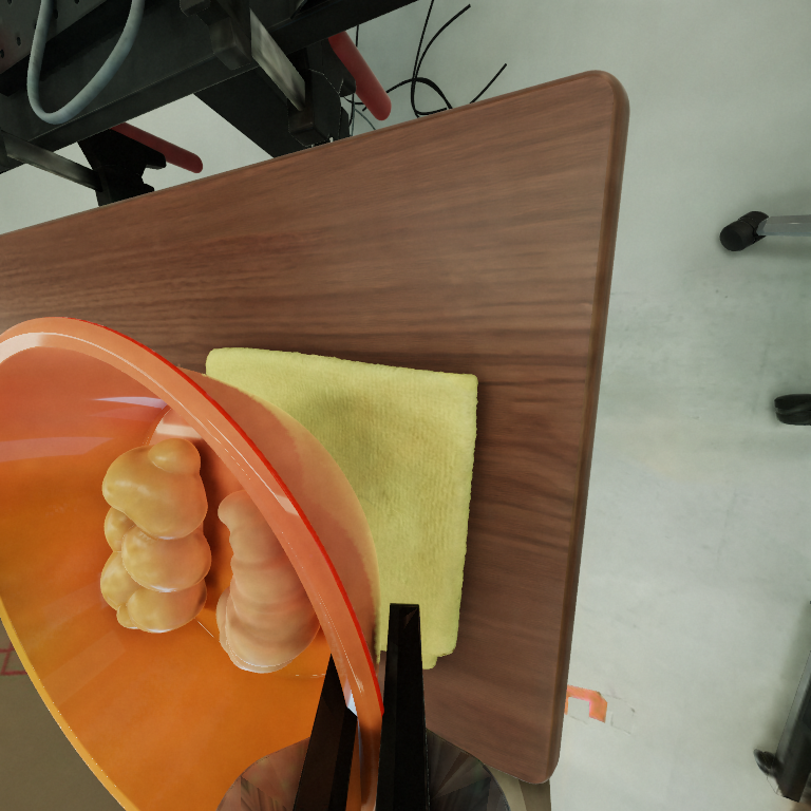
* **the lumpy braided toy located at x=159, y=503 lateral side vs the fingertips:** left
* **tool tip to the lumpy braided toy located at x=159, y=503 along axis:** 27 millimetres
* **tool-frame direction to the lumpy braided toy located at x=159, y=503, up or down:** up
